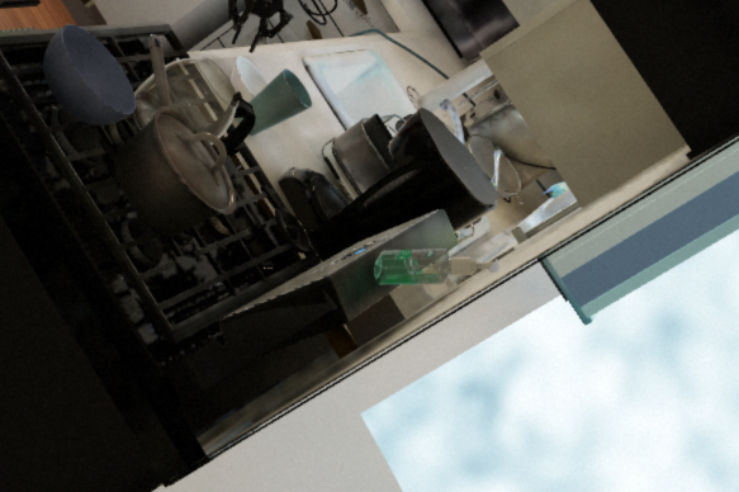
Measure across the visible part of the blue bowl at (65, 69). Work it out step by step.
True size ≈ 16.0 cm
Edges: (49, 42), (124, 117)
Size in pixels = √((124 - 49)² + (117 - 42)²) = 106 px
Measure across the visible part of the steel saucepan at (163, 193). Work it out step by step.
True size ≈ 16.3 cm
Edges: (128, 141), (188, 229)
Size in pixels = √((188 - 128)² + (229 - 141)²) = 107 px
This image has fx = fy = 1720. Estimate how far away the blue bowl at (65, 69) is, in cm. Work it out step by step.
Depth = focal length · true size / size in pixels = 1720 · 16.0 / 106 = 259.6 cm
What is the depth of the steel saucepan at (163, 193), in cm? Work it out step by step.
Depth = focal length · true size / size in pixels = 1720 · 16.3 / 107 = 262.0 cm
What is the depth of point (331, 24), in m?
5.164
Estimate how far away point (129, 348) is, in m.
2.366
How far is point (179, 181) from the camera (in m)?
2.549
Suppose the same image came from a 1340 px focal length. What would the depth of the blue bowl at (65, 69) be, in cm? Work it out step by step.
Depth = focal length · true size / size in pixels = 1340 · 16.0 / 106 = 202.3 cm
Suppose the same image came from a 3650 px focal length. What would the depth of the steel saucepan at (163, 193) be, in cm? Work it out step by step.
Depth = focal length · true size / size in pixels = 3650 · 16.3 / 107 = 556.0 cm
